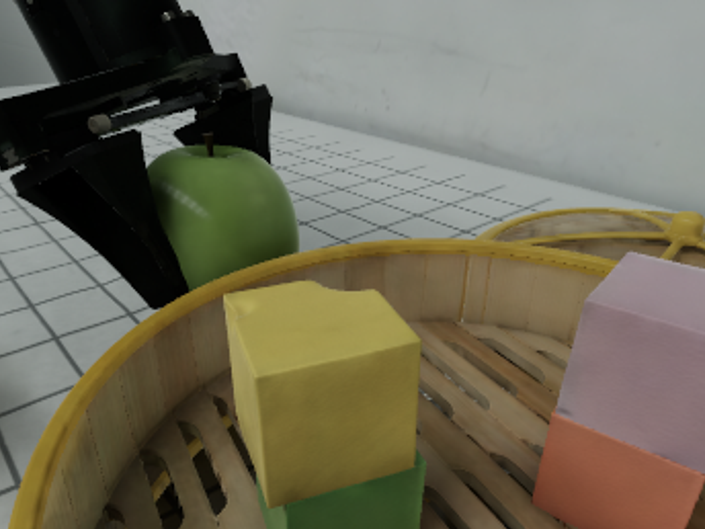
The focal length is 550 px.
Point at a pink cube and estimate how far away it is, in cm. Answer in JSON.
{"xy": [630, 349], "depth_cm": 12.4}
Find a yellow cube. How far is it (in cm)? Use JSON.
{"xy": [355, 359], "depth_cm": 10.7}
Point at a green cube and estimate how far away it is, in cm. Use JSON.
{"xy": [390, 513], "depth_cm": 13.2}
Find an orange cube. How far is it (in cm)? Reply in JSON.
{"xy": [626, 517], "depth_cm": 13.9}
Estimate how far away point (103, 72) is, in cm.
20.6
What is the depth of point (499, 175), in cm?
53.9
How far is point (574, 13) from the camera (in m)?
0.46
